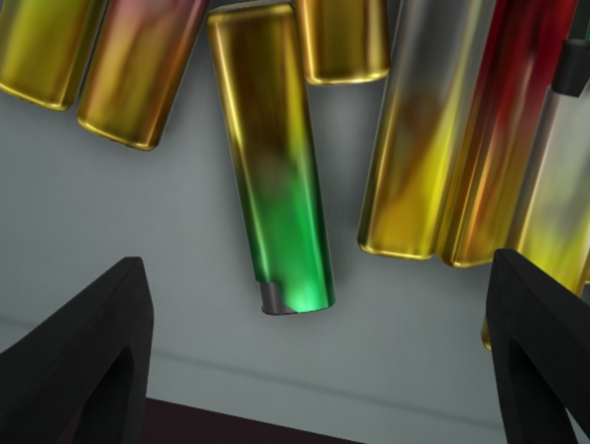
depth at the green-gold lighter at <295, 260>:
7 in.
camera-to-point <271, 136> distance:
7 in.
distance from camera to the pink-yellow lighter at <144, 77>:
6 in.
point <71, 98> z-depth:
7 in.
shallower of point <536, 203> and point <9, 425>:
Point <9, 425>.
distance from camera to point <90, 288>:
4 in.
depth at point <298, 275>:
7 in.
